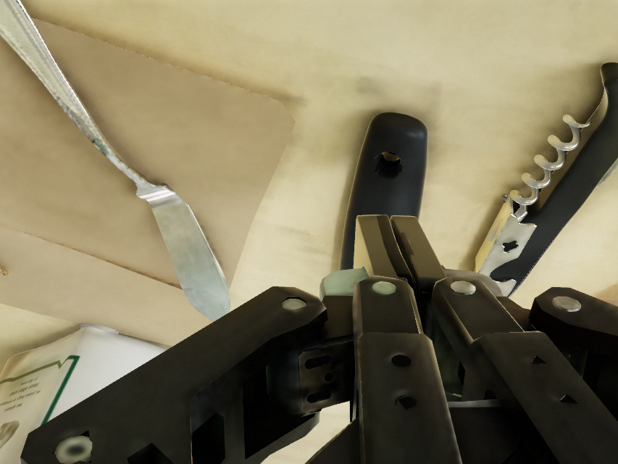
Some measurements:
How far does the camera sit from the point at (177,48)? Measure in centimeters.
20.5
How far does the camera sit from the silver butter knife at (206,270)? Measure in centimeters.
28.0
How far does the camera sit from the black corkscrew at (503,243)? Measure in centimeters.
24.8
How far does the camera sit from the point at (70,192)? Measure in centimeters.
26.9
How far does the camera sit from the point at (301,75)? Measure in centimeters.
20.8
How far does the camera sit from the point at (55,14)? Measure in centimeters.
20.1
